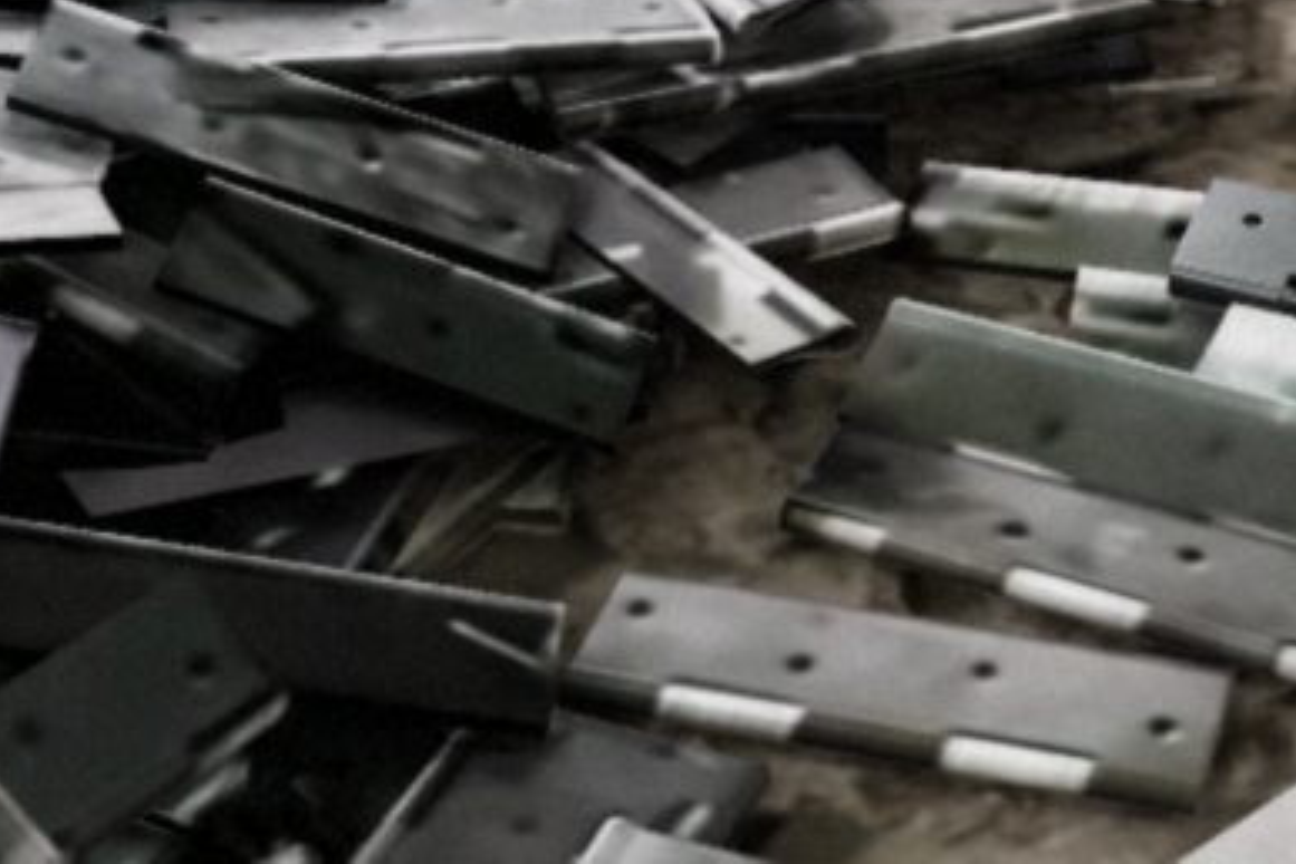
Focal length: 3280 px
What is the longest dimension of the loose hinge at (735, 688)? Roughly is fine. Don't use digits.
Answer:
twelve centimetres
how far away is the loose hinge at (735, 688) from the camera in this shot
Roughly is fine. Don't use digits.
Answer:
sixty-two centimetres
